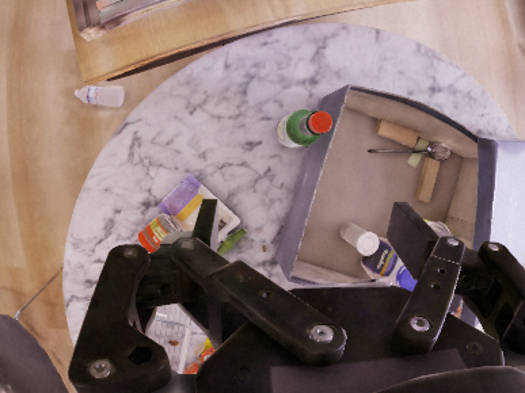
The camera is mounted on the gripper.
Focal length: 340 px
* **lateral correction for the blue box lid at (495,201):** right
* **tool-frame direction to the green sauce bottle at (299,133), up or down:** down
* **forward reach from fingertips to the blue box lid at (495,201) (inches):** 8.5
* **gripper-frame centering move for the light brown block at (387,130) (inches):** right 8.0, down 1.6
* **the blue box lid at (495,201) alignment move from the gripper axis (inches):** right 13.7, down 4.1
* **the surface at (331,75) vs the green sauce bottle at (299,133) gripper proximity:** green sauce bottle at (299,133)
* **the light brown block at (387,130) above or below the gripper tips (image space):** above
